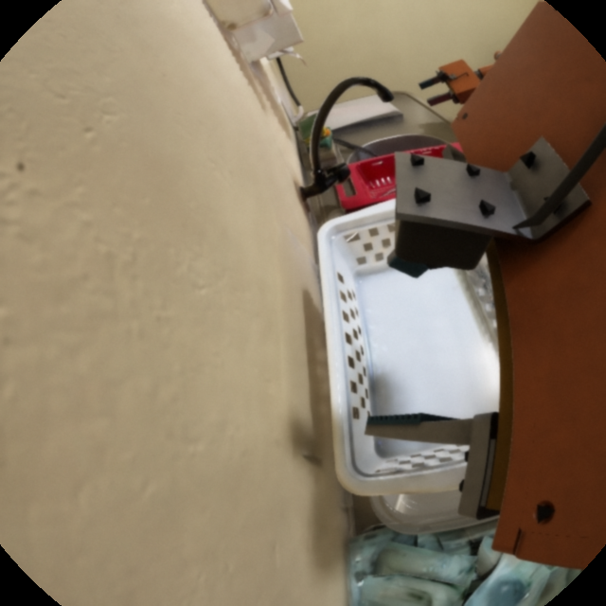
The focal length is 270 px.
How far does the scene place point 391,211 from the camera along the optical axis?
24.4cm

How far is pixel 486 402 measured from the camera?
194 millimetres

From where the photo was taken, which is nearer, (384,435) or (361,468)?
(384,435)

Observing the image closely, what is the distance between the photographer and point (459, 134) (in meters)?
0.086

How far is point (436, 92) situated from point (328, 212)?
1581 millimetres

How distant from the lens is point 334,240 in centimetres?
26.7

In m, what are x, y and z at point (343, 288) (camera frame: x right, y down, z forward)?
(0.037, -0.014, 0.246)

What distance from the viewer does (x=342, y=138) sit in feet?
2.626

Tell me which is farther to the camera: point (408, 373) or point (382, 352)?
point (382, 352)

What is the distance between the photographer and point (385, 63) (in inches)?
43.78

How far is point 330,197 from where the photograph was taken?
63.8cm

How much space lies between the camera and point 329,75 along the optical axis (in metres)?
1.199

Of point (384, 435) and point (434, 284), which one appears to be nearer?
point (384, 435)

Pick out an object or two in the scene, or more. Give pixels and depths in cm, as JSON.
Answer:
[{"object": "tap", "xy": [323, 184], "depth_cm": 49.2}, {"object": "pale green pouch", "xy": [408, 563], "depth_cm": 16.7}]

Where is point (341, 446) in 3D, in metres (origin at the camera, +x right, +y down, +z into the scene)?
(0.026, 0.096, 0.159)

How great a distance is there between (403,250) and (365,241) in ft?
0.720

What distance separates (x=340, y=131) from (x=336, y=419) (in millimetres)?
945

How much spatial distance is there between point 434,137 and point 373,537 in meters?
0.952
